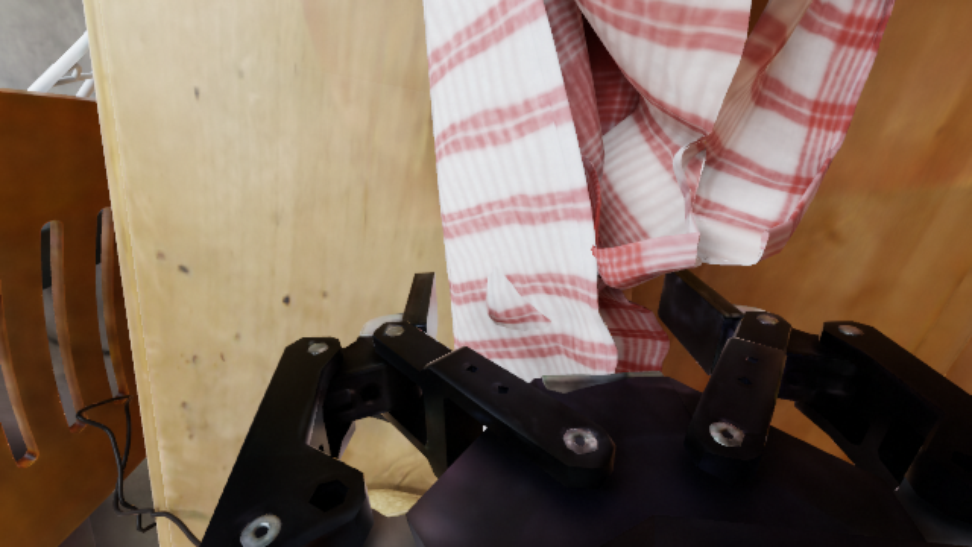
claw alignment to the spot at pixel (x=454, y=249):
Left by 4 cm and up by 1 cm.
fingertip-to-spot at pixel (x=25, y=303) lateral offset:
Left by 35 cm.
remaining stroke from the gripper tips to the spot at pixel (x=6, y=190):
13 cm.
